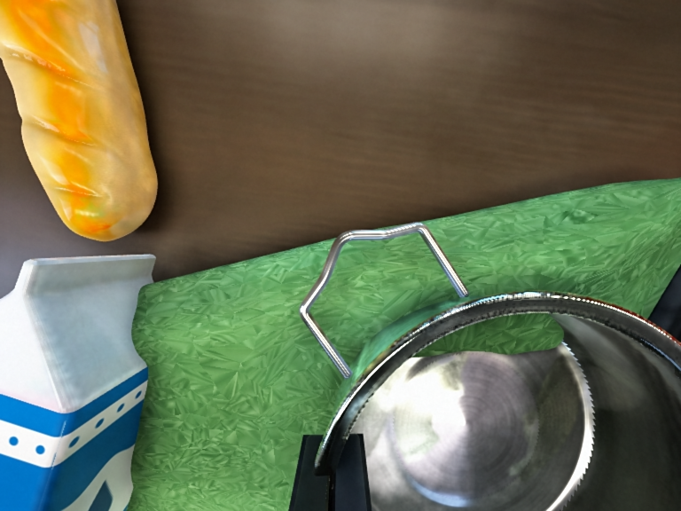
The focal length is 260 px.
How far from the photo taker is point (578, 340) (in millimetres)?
79

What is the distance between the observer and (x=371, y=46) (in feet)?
0.318

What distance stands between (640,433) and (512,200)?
0.257 ft

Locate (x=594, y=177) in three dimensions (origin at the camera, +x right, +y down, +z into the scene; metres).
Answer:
(0.097, -0.030, 0.098)

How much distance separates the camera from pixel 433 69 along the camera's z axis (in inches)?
3.82

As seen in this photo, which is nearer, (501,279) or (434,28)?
(501,279)

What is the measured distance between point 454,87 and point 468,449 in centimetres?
12.8

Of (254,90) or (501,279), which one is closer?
(501,279)

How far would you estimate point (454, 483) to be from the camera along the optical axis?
84mm

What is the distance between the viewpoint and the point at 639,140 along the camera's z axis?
0.097 meters

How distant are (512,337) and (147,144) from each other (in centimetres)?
14.3

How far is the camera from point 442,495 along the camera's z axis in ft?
0.275

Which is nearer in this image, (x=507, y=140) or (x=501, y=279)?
(x=501, y=279)

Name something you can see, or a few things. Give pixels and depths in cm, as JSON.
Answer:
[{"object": "toy bread loaf", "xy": [66, 103], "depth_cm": 7.6}]

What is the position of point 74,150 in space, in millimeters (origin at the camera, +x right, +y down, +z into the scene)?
(-79, -31, 76)

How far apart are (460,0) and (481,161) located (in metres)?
0.060

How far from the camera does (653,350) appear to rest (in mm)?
55

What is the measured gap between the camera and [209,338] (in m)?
0.075
